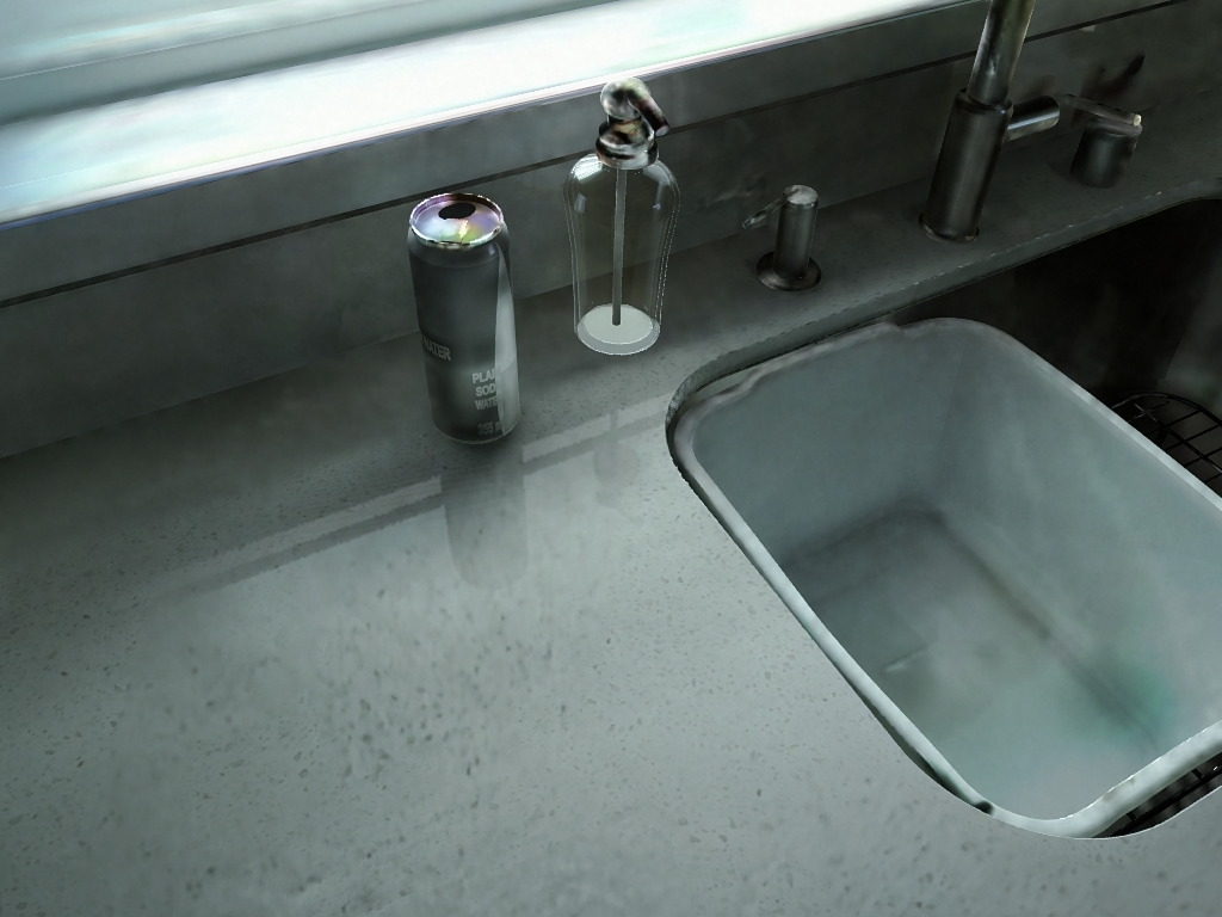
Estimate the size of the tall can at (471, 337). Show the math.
True size: about 15.9 cm
Edges: (452, 193), (485, 442)
Size in pixels = sqrt((485 - 452)^2 + (442 - 193)^2) = 251 px
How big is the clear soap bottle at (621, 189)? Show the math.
True size: about 19.3 cm
Edges: (621, 76), (621, 354)
Size in pixels = 354 - 76 = 278 px
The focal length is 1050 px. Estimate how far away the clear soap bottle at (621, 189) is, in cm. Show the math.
Depth = focal length * true size / size in pixels = 1050 * 19.3 / 278 = 72.9 cm
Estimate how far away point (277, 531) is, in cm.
63.2
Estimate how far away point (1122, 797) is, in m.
0.548
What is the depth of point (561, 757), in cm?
53.1
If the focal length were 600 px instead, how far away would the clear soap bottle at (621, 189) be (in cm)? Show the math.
Depth = focal length * true size / size in pixels = 600 * 19.3 / 278 = 41.7 cm
